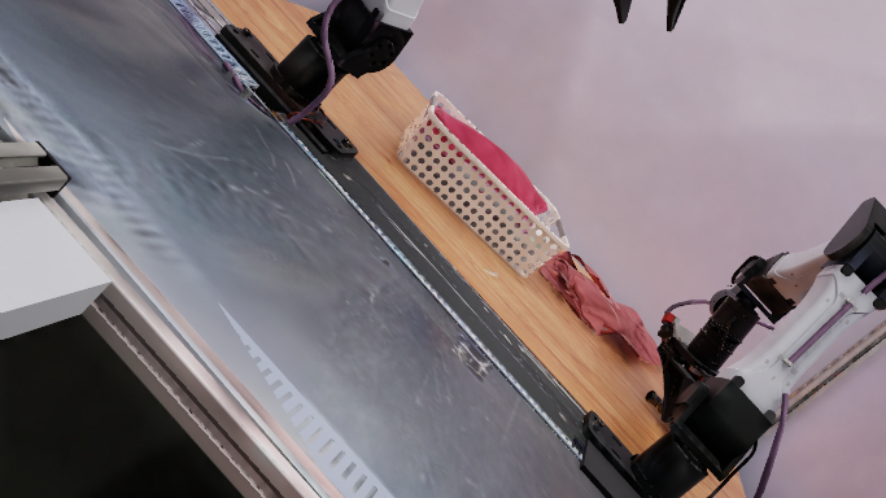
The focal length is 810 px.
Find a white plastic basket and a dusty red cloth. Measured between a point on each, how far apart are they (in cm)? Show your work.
White plastic basket: at (401, 157), depth ~ 114.7 cm
Dusty red cloth: at (601, 319), depth ~ 131.6 cm
Difference in the image plane ~ 39.3 cm
Depth difference = 131.6 - 114.7 = 16.9 cm
Total distance = sqrt(difference in the image plane**2 + depth difference**2) = sqrt(39.3**2 + 16.9**2) = 42.8 cm
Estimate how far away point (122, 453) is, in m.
1.434
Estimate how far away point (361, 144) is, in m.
1.068
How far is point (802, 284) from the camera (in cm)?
112.4
